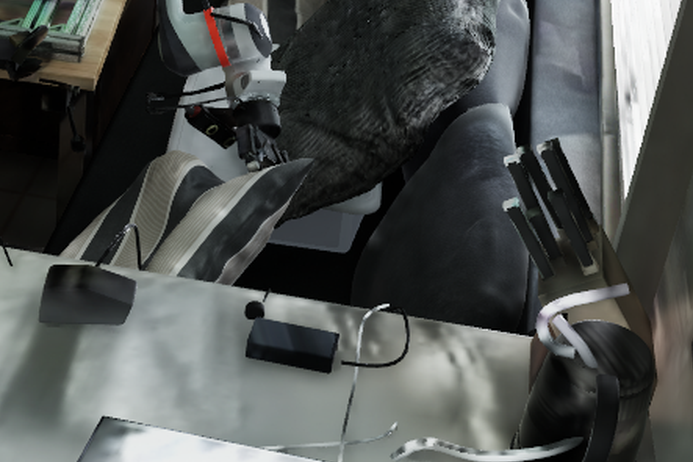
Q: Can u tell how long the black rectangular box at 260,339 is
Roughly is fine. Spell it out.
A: eleven centimetres
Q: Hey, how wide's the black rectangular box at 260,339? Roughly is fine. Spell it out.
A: six centimetres
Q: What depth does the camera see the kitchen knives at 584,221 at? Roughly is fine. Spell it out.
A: one hundred seventy-five centimetres
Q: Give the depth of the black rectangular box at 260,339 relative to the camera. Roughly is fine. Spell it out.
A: one hundred seventy-eight centimetres
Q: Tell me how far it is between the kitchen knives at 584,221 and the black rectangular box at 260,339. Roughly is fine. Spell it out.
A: forty-two centimetres
